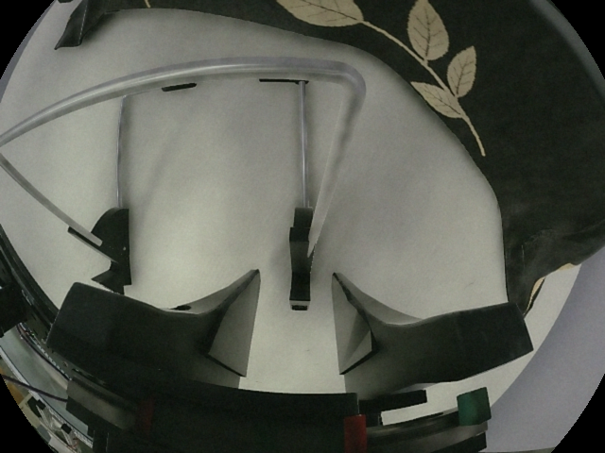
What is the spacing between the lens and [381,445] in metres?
0.022

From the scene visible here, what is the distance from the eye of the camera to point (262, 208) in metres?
0.162

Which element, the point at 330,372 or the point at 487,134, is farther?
the point at 330,372

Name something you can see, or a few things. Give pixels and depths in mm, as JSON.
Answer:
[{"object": "metal stand", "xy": [112, 229], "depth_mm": 136}]

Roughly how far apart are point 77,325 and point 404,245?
0.638 ft

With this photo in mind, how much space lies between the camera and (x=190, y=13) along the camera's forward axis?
0.127 meters

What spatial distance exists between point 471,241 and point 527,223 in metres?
0.066

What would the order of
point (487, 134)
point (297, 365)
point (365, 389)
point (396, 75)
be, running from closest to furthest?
1. point (365, 389)
2. point (487, 134)
3. point (396, 75)
4. point (297, 365)

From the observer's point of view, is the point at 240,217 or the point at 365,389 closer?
the point at 365,389

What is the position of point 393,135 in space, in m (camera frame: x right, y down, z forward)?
(0.070, -0.070, 0.159)

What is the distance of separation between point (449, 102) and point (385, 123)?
5.3cm

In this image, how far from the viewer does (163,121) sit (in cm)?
14.5

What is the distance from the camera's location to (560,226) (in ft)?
0.373

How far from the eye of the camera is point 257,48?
0.140 meters

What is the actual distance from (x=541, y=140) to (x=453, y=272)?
14.1 cm

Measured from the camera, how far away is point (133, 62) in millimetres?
131

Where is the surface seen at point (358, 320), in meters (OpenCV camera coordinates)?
(0.021, 0.035, 0.080)

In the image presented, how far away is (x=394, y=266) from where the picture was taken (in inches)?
6.99
